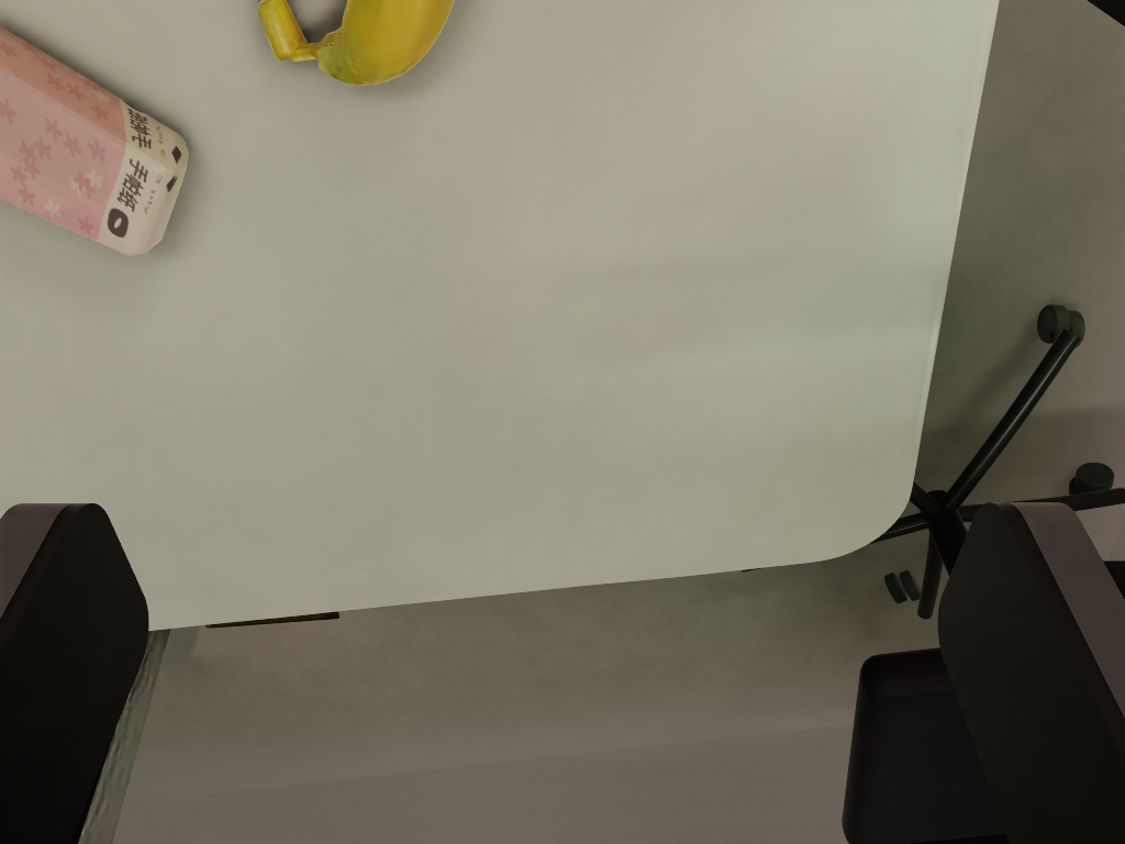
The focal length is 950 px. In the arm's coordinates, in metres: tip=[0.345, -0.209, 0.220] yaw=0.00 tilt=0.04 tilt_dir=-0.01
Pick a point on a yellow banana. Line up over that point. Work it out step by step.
Yellow banana: pixel (380, 46)
Where the gripper would land: above the picture
Offset right in the picture ≈ -0.049 m
Offset up in the picture ≈ -0.039 m
Picture right, in the arm's axes = (cos(yaw), sin(yaw)) = (cos(0.00), sin(0.00)) = (1.000, 0.000)
Picture up, in the arm's axes = (-sin(yaw), cos(yaw)) = (0.000, 1.000)
Move = offset right × picture right + offset up × picture up = -0.049 × (1.000, 0.000) + (-0.039) × (0.000, 1.000) = (-0.049, -0.039) m
New position = tip + move = (0.345, -0.209) + (-0.049, -0.039) = (0.296, -0.248) m
Length of the move = √((-0.049)² + (-0.039)²) = 0.063 m
Already lined up (within 0.02 m)? 0.063 ≥ 0.02, so no
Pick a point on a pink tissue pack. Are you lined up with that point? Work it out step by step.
Pink tissue pack: pixel (49, 167)
Where the gripper would land: above the picture
Offset right in the picture ≈ -0.175 m
Offset up in the picture ≈ -0.081 m
Picture right, in the arm's axes = (cos(yaw), sin(yaw)) = (cos(0.00), sin(0.00)) = (1.000, 0.000)
Picture up, in the arm's axes = (-sin(yaw), cos(yaw)) = (0.000, 1.000)
Move = offset right × picture right + offset up × picture up = -0.175 × (1.000, 0.000) + (-0.081) × (0.000, 1.000) = (-0.175, -0.081) m
New position = tip + move = (0.345, -0.209) + (-0.175, -0.081) = (0.170, -0.290) m
Length of the move = √((-0.175)² + (-0.081)²) = 0.193 m
Lined up (within 0.02 m)? 0.193 ≥ 0.02, so no
